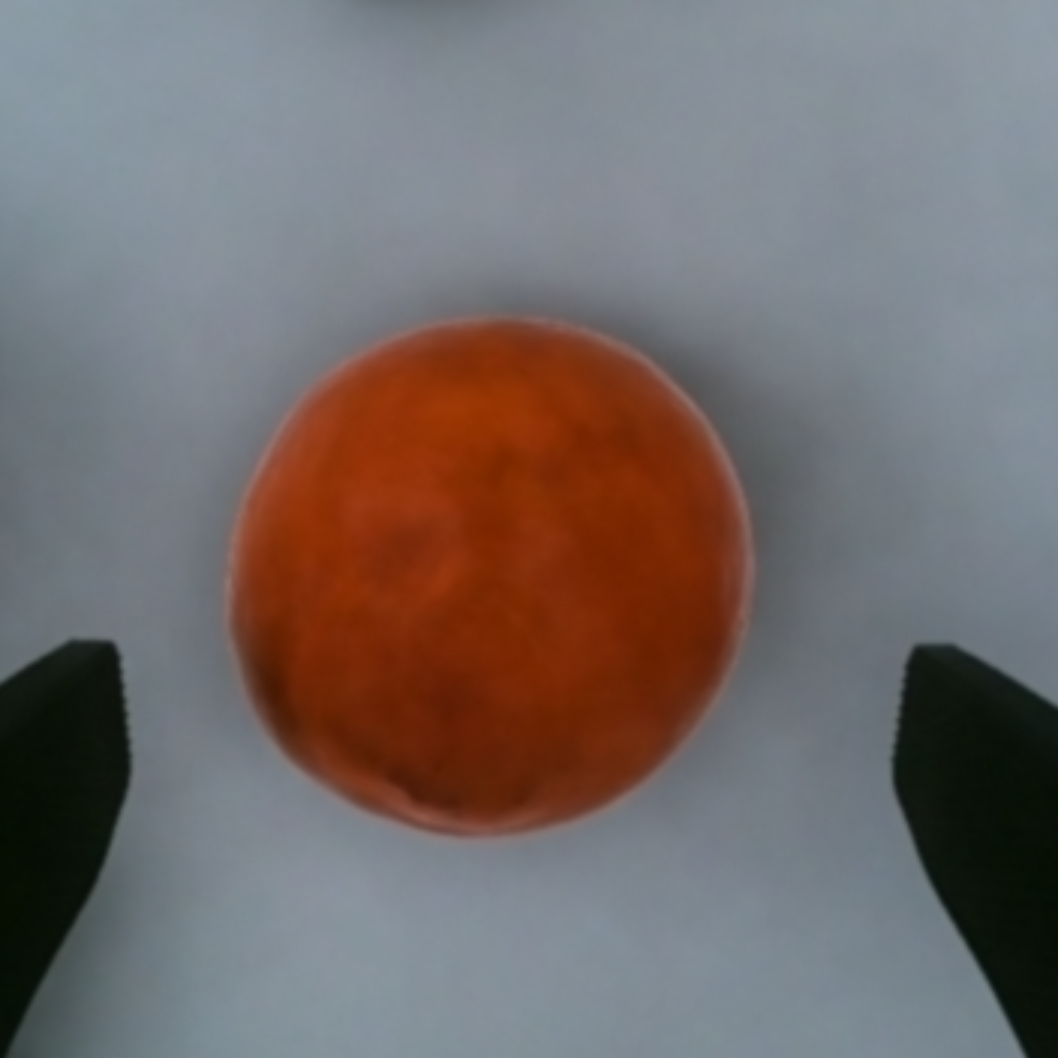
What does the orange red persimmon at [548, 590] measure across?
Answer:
68 mm
